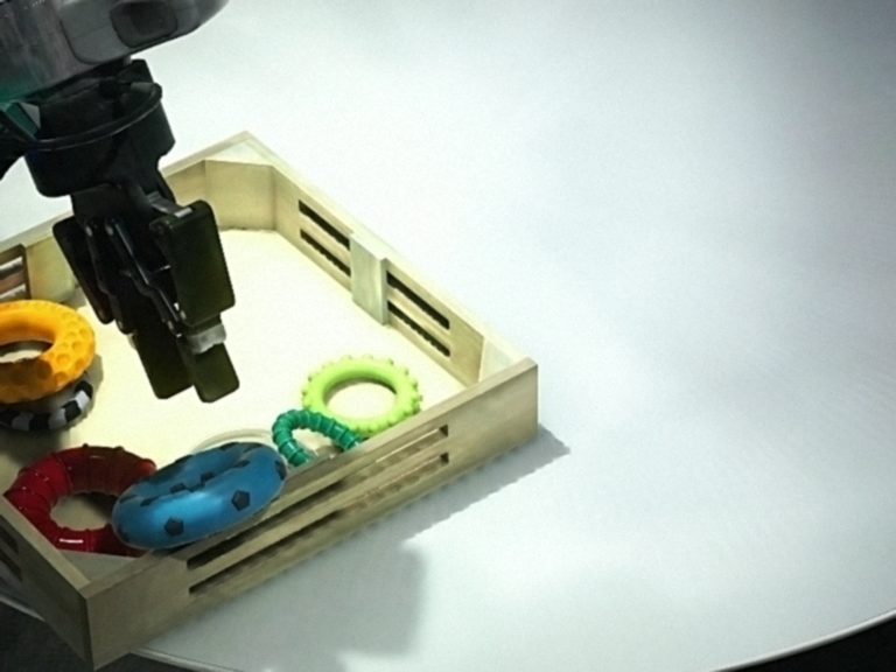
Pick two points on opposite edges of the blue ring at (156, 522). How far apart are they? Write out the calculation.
Actual size ≈ 9.4 cm
Edge pixels: (112, 521), (285, 470)
Size in pixels = sqrt((285 - 112)^2 + (521 - 470)^2) = 180 px
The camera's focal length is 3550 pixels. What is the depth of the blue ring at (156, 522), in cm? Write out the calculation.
Depth = focal length * actual size / size in pixels = 3550 * 9.4 / 180 = 185.4 cm
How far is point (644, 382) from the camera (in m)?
2.024
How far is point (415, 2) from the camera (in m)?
2.321
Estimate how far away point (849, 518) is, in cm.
193.4
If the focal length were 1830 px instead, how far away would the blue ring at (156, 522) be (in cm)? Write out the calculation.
Depth = focal length * actual size / size in pixels = 1830 * 9.4 / 180 = 95.6 cm
